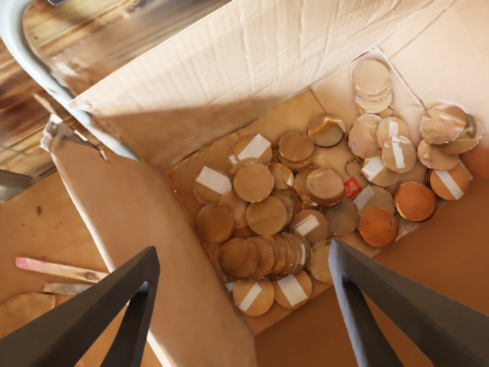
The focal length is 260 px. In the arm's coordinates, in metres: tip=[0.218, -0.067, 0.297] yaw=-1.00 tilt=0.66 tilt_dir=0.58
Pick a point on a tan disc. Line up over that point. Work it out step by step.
Tan disc: at (272, 211)
Where the gripper would land: (245, 235)
Gap right in the image ~ 0.034 m
Gap up in the image ~ 0.028 m
Image right, in the arm's axes = (cos(yaw), sin(yaw)) = (cos(-1.00), sin(-1.00)) = (0.540, -0.841)
Image up, in the arm's axes = (-sin(yaw), cos(yaw)) = (0.841, 0.540)
Move = gap right * image right + gap up * image up = 0.034 * (0.540, -0.841) + 0.028 * (0.841, 0.540) = (0.042, -0.013) m
New position = tip + move = (0.218, -0.067) + (0.042, -0.013) = (0.260, -0.080) m
Distance to move = sqrt(0.042**2 + (-0.013)**2) = 0.044 m
Lined up before the move (within 0.02 m)? 0.044 >= 0.02, so no
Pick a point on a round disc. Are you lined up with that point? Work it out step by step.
Round disc: at (446, 185)
Where the gripper would land: (245, 235)
Gap right in the image ~ 0.259 m
Gap up in the image ~ 0.051 m
Image right, in the arm's axes = (cos(yaw), sin(yaw)) = (cos(-1.00), sin(-1.00)) = (0.540, -0.841)
Image up, in the arm's axes = (-sin(yaw), cos(yaw)) = (0.841, 0.540)
Move = gap right * image right + gap up * image up = 0.259 * (0.540, -0.841) + 0.051 * (0.841, 0.540) = (0.183, -0.190) m
New position = tip + move = (0.218, -0.067) + (0.183, -0.190) = (0.401, -0.257) m
Distance to move = sqrt(0.183**2 + (-0.190)**2) = 0.264 m
Lined up (within 0.02 m)? 0.264 >= 0.02, so no
